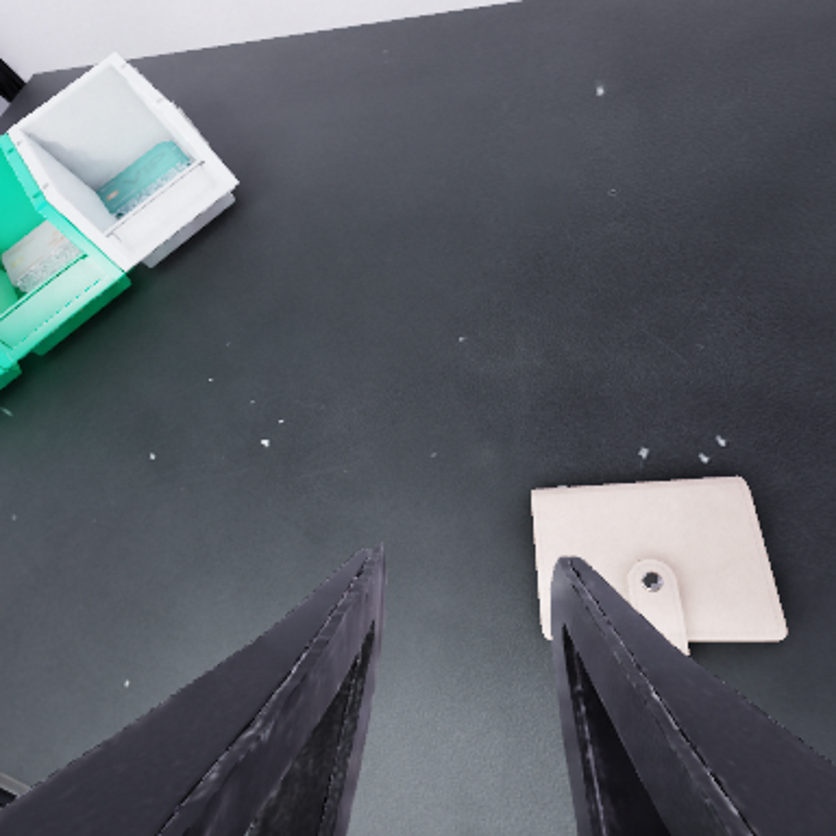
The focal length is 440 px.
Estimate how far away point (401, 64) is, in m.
0.434
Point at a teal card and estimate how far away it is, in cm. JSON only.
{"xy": [149, 162], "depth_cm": 44.7}
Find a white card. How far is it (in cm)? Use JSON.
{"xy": [51, 236], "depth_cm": 42.7}
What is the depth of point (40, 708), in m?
0.271
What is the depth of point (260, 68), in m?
0.491
